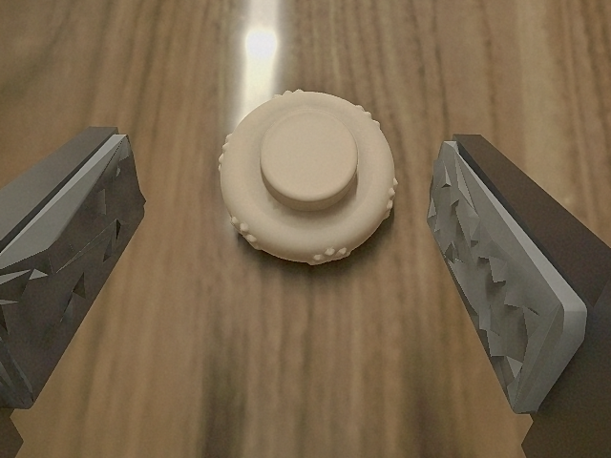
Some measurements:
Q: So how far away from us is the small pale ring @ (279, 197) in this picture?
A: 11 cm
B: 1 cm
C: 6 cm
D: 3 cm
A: A: 11 cm
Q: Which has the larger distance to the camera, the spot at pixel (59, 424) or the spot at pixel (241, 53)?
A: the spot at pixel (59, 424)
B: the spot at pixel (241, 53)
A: B: the spot at pixel (241, 53)
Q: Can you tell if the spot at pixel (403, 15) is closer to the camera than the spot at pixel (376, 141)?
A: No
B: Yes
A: A: No
